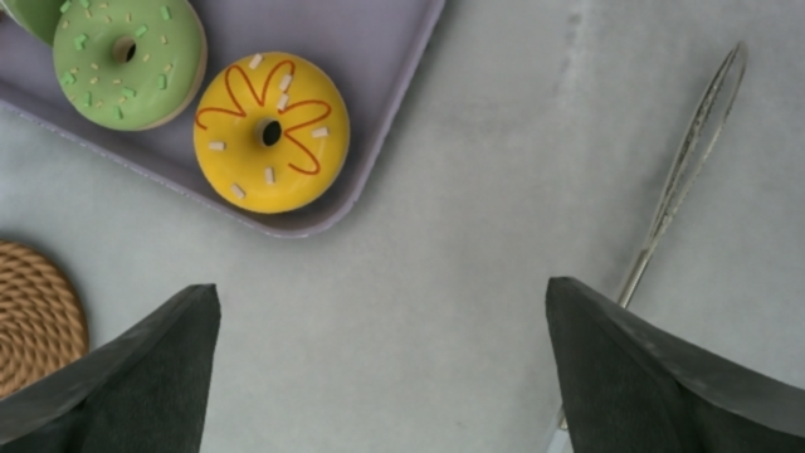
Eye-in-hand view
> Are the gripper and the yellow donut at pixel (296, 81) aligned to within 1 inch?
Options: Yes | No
No
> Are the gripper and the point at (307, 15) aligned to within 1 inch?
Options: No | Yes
No
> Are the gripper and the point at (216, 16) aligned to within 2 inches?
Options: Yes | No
No
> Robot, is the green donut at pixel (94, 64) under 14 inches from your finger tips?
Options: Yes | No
Yes
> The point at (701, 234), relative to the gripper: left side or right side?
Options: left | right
right
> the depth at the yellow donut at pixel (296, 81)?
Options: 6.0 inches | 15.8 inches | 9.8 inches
9.8 inches
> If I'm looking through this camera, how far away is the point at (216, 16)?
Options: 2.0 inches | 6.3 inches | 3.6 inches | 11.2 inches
11.2 inches
